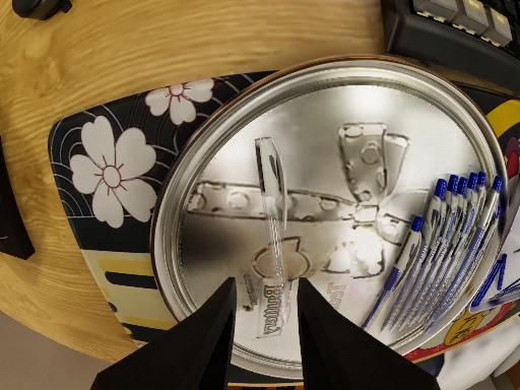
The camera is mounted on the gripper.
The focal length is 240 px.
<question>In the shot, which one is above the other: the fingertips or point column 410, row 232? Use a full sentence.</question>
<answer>In the shot, point column 410, row 232 is above the fingertips.</answer>
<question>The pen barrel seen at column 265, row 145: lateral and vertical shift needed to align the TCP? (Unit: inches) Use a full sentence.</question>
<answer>Aligning the claw with the pen barrel seen at column 265, row 145 in the gripper's frame takes 0.1 inches left and 2.3 inches up.</answer>
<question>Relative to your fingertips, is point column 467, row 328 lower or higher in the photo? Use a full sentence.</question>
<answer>Point column 467, row 328 is lower in the photo.</answer>
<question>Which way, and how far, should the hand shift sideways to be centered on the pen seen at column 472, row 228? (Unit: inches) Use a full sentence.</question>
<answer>Seen from the wrist camera, the pen seen at column 472, row 228 is offset from the fingertips by 5.7 inches right.</answer>
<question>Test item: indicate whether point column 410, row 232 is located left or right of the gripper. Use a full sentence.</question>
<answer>Relative to the gripper, point column 410, row 232 is on the right.</answer>
